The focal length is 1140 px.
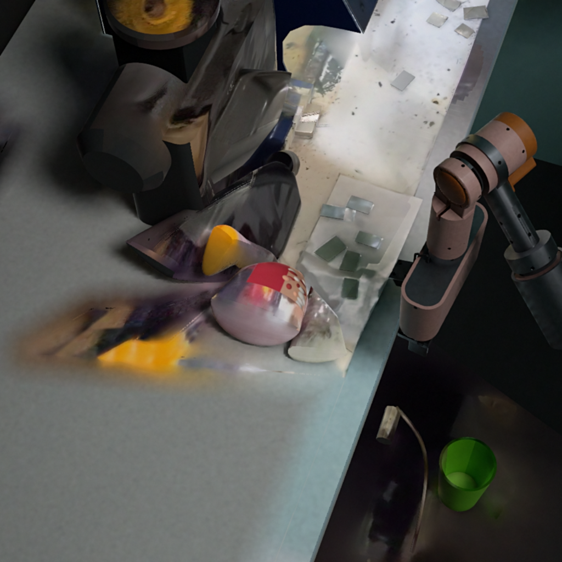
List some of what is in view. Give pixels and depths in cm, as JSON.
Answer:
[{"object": "packet", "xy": [275, 312], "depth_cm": 142.4}, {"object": "green container", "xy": [467, 460], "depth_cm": 183.2}]

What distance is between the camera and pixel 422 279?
1215 mm

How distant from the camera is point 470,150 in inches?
43.35

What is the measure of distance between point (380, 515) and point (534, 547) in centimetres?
24.8

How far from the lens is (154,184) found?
1394mm

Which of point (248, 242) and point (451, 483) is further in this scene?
point (451, 483)

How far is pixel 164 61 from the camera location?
1.368m

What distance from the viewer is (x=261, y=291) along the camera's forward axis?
1426mm

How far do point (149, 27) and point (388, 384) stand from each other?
0.866 metres

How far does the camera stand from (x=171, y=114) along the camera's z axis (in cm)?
137.6

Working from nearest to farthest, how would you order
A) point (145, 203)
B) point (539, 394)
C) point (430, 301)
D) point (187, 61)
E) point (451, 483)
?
1. point (430, 301)
2. point (187, 61)
3. point (145, 203)
4. point (451, 483)
5. point (539, 394)

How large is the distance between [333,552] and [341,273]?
54.5 cm

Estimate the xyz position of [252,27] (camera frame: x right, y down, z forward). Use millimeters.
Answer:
(-36, -319, 1440)

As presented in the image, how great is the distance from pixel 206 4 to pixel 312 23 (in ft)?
0.772

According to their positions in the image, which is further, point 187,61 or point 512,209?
point 187,61

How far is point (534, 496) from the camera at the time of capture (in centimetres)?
186.1

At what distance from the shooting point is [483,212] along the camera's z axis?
4.109ft

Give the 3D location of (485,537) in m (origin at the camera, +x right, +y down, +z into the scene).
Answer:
(0.327, 0.411, 1.829)
